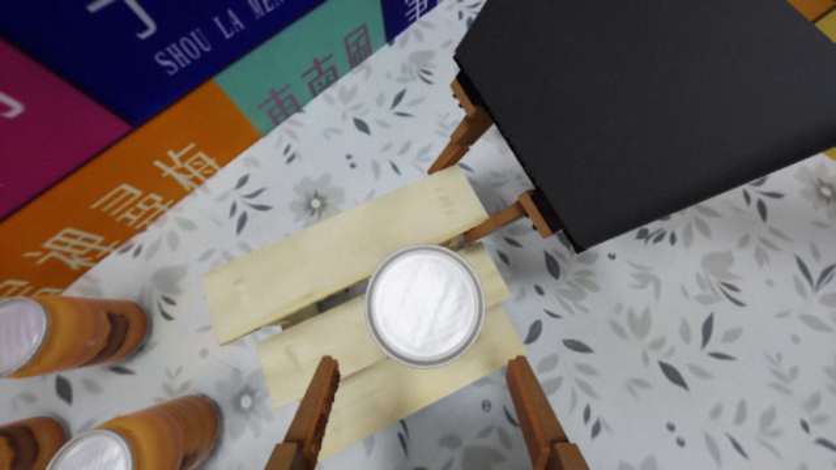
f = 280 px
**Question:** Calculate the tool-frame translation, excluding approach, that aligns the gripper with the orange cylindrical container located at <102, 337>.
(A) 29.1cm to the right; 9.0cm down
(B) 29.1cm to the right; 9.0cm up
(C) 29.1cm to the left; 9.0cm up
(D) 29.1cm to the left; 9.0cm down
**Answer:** D

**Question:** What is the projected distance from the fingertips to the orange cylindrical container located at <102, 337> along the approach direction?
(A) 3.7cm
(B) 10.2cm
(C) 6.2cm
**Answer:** B

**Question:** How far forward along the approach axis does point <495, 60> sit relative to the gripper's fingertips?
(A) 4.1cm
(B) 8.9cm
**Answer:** B

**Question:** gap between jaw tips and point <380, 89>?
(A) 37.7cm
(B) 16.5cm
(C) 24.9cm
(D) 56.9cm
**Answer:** A

